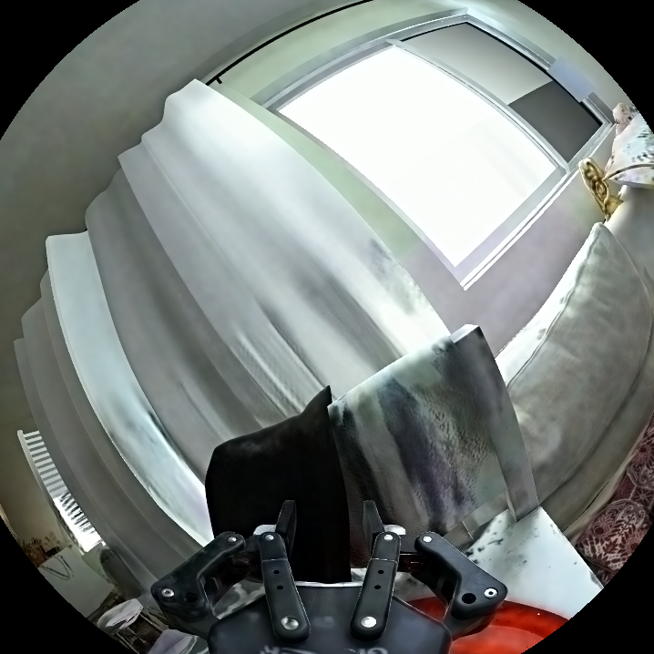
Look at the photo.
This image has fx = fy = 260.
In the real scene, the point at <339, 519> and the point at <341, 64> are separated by 1.42m, point to point.
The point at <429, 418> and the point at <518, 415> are 0.26m apart.
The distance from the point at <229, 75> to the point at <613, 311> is 1.55m.
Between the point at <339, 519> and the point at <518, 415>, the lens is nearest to the point at <339, 519>.
